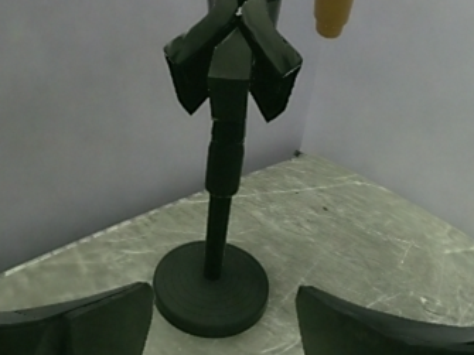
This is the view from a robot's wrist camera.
Input: Along the gripper's forward direction, how far do the fingertips have left to the black round-based stand seen at x=256, y=53? (Unit: inches) A rough figure will do. Digits only.
Output: 3
Input: Along the gripper's forward direction, how far do the fingertips have left to the surface at x=330, y=27? (Unit: inches) A rough figure will do. Digits only.
Output: 7
Input: Along the gripper's forward direction, how far do the fingertips have left to the surface at x=187, y=70? (Unit: inches) A rough figure will do. Digits only.
Output: 3
